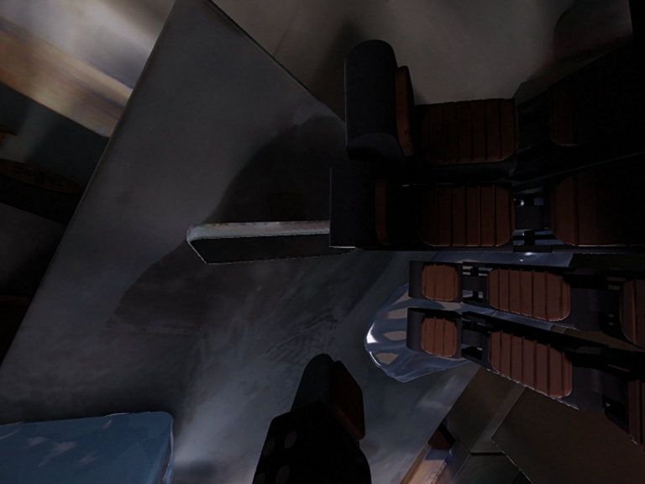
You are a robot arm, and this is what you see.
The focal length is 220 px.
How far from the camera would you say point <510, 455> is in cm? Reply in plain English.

40.1 cm, roughly.

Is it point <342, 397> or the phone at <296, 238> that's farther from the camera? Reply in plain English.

The phone at <296, 238>, it's more distant.

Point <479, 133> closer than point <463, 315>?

Yep

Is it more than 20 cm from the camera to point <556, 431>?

Yep

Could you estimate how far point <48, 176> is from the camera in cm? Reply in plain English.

50.4 cm.

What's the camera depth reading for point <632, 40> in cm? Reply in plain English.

Close to 4.4 cm.

